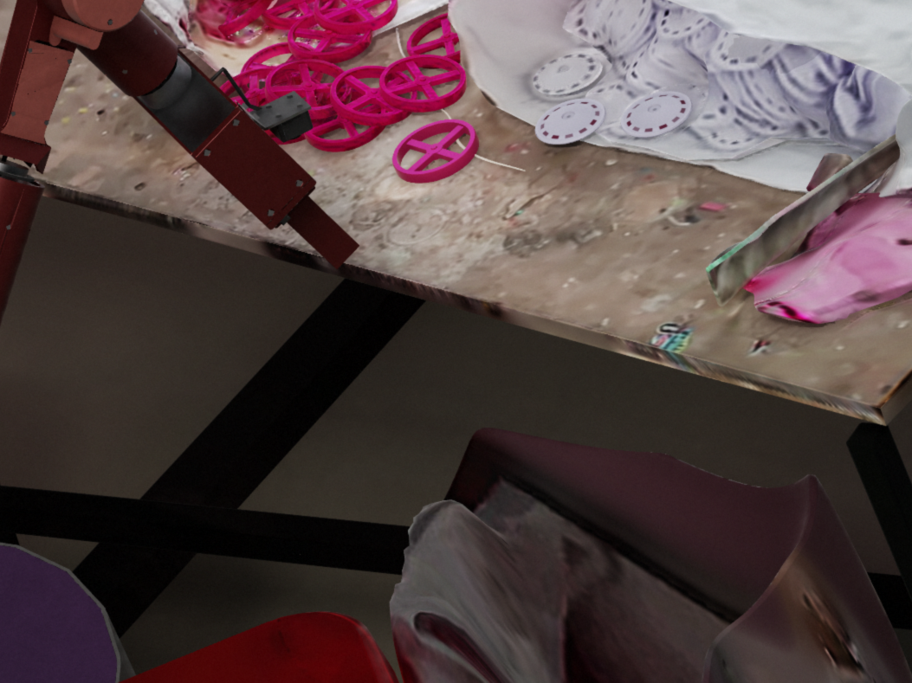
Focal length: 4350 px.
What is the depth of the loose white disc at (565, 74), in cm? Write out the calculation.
Actual size ≈ 5.2 cm
Endpoints: (533, 85), (601, 62)
Apparent size = √((601 - 533)² + (85 - 62)²) = 72 px
Depth = focal length · actual size / apparent size = 4350 · 5.2 / 72 = 314.2 cm
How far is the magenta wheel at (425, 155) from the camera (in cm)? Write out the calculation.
Actual size ≈ 6.4 cm
Endpoints: (395, 168), (476, 134)
Apparent size = √((476 - 395)² + (168 - 134)²) = 88 px
Depth = focal length · actual size / apparent size = 4350 · 6.4 / 88 = 316.4 cm
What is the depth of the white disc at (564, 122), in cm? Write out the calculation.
Actual size ≈ 5.3 cm
Endpoints: (535, 133), (605, 109)
Apparent size = √((605 - 535)² + (133 - 109)²) = 74 px
Depth = focal length · actual size / apparent size = 4350 · 5.3 / 74 = 311.6 cm
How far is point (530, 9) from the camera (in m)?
3.188
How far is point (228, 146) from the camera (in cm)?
278.0
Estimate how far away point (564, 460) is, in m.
3.278
